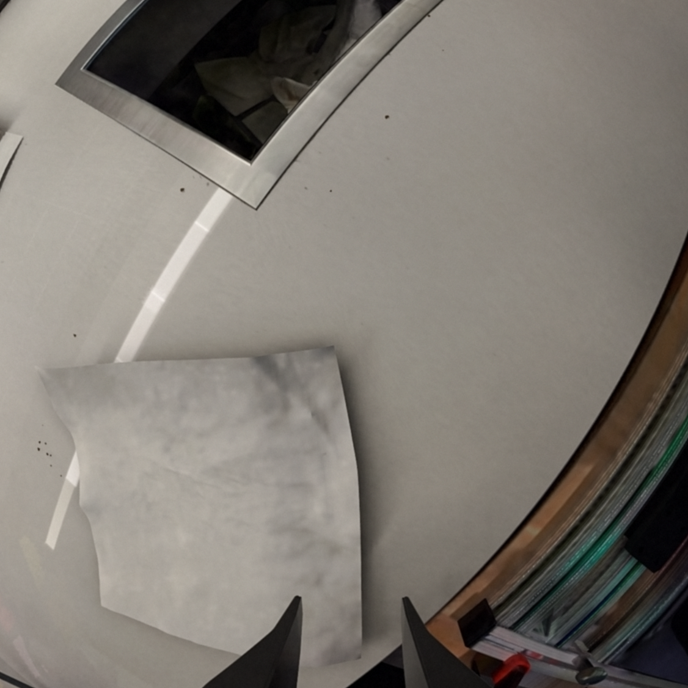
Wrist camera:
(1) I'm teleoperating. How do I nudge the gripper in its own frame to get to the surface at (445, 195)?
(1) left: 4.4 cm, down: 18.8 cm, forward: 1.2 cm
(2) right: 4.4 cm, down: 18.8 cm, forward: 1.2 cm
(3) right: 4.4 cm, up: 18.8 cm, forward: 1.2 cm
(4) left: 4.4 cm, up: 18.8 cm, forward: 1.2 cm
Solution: (3) right: 4.4 cm, up: 18.8 cm, forward: 1.2 cm
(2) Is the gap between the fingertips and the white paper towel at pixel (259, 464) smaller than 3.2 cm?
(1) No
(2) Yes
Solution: (1) No
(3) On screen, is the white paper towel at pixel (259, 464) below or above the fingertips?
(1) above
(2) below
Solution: (1) above
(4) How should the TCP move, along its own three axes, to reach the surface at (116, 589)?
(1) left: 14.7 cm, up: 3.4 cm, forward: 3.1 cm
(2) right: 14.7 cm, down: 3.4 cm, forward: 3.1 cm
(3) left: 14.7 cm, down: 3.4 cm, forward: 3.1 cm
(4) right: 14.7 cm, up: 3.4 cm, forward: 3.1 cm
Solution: (3) left: 14.7 cm, down: 3.4 cm, forward: 3.1 cm
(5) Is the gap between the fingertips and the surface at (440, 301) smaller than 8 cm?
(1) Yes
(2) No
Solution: (2) No
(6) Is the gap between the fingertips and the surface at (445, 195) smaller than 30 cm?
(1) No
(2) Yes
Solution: (2) Yes
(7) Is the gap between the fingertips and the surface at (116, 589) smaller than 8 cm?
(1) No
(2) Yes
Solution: (1) No
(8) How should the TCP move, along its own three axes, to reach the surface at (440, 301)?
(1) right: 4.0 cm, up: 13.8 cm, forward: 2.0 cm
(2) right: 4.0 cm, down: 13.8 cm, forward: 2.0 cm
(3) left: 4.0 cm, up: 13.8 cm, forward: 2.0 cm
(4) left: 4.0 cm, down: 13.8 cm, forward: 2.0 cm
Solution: (1) right: 4.0 cm, up: 13.8 cm, forward: 2.0 cm
